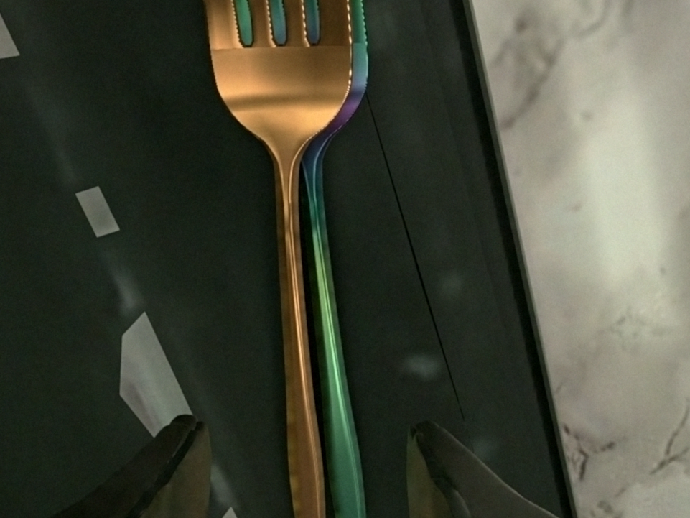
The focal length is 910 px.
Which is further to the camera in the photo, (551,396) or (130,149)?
(551,396)

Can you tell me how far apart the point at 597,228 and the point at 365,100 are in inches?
2.15

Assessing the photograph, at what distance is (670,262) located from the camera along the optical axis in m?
0.190

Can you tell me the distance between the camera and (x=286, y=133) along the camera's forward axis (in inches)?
6.67

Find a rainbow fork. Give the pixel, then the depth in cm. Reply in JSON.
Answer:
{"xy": [319, 263], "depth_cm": 17.8}

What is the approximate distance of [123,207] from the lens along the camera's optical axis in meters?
0.180

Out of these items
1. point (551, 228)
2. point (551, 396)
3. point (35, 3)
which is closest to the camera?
point (35, 3)

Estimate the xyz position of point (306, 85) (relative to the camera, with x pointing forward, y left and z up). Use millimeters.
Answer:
(167, 7, 32)

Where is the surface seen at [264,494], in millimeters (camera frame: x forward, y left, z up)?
(215, 19, -57)

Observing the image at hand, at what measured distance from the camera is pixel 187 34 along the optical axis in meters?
0.165

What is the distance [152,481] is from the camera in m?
0.114

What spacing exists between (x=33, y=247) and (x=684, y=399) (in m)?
0.146

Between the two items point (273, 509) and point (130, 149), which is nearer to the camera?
point (130, 149)

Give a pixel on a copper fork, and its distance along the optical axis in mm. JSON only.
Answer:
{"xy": [263, 102], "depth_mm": 168}

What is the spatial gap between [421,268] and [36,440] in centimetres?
9.7

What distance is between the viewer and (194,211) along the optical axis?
181 millimetres

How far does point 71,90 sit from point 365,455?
0.104 meters

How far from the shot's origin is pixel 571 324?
0.642 feet

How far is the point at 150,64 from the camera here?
16.8cm
